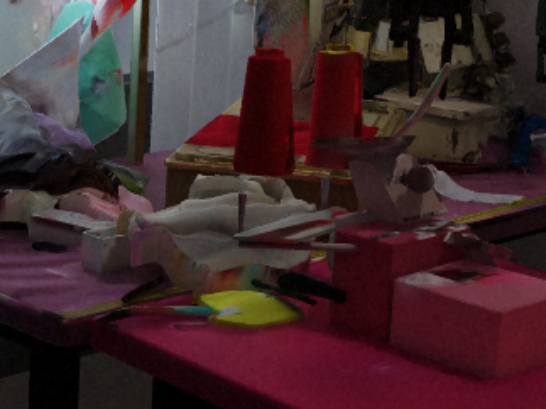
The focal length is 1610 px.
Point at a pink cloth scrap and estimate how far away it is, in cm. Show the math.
Pixel: (83, 207)
Edge pixels: (68, 211), (145, 199)
Apparent size = √((145 − 68)² + (211 − 199)²) = 78 px
True size ≈ 9.3 cm
Depth = focal length × true size / apparent size = 1610 × 9.3 / 78 = 192.0 cm
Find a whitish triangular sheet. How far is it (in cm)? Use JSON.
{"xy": [56, 97], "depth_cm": 189.8}
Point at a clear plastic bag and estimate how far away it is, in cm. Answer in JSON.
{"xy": [16, 142], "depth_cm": 179.4}
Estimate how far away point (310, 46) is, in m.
1.853
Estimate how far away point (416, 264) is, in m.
1.494
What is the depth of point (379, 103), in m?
2.275
